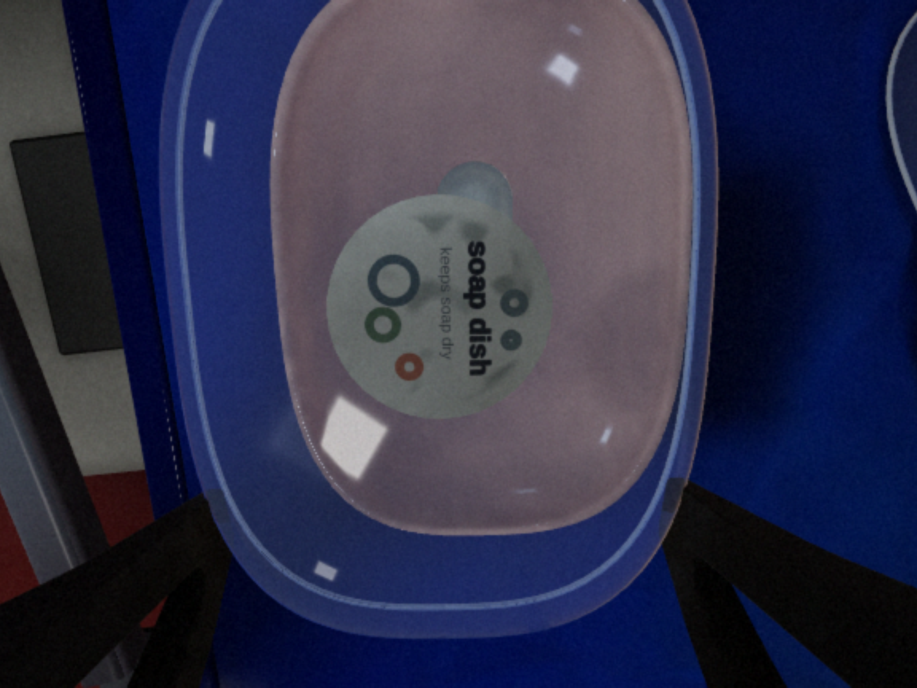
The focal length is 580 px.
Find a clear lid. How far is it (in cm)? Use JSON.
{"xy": [320, 332], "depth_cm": 9.2}
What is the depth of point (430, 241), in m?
0.09
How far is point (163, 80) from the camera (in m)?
0.16
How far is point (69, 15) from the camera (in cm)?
15.4
